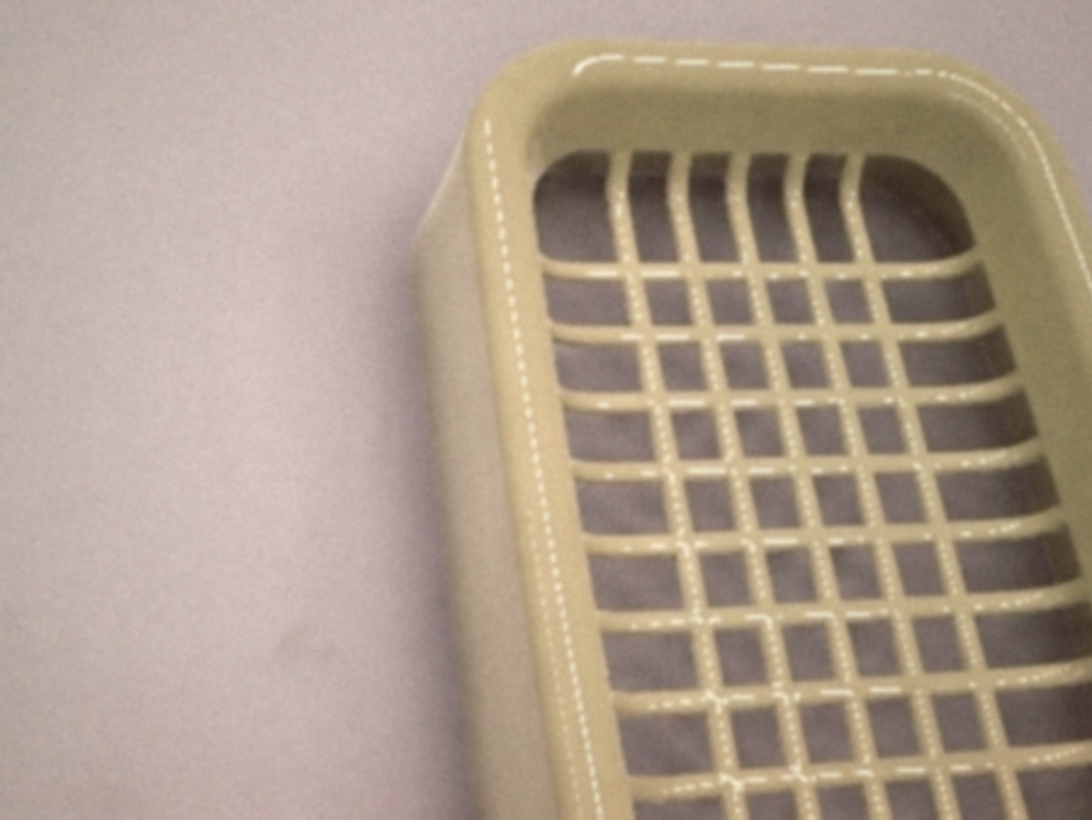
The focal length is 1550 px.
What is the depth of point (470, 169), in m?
0.192
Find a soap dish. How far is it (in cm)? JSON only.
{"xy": [492, 458], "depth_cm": 18.0}
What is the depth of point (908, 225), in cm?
24.3
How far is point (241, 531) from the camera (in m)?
0.198
